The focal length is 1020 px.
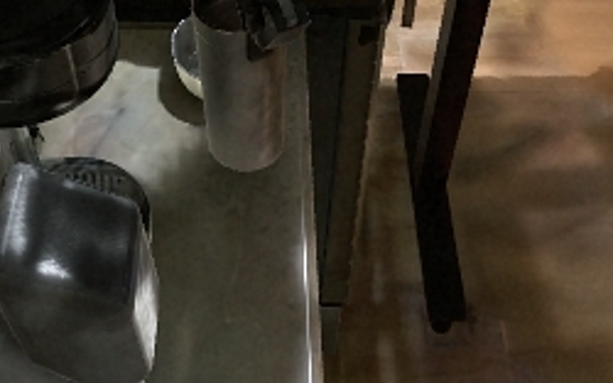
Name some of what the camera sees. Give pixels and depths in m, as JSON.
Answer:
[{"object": "steel tumbler", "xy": [241, 92], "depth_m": 0.867}]

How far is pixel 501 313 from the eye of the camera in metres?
1.909

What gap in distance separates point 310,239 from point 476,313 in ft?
3.321

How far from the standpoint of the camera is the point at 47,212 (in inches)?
19.13

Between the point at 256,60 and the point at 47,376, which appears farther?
the point at 256,60

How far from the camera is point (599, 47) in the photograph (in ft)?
7.703

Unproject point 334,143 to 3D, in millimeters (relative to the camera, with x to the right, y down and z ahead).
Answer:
(38, -63, 1345)

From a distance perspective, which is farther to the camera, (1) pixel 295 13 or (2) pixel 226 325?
(2) pixel 226 325

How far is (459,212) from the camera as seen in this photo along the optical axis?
2046 mm

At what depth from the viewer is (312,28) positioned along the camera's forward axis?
1.154 meters

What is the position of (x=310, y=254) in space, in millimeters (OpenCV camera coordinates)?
(4, 58, 954)

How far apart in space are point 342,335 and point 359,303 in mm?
75

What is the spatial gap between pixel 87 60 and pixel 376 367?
1.235 meters

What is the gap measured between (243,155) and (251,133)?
32 millimetres

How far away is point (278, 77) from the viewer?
877 mm

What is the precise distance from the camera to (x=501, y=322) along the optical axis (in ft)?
6.221

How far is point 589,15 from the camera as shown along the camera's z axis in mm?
2413
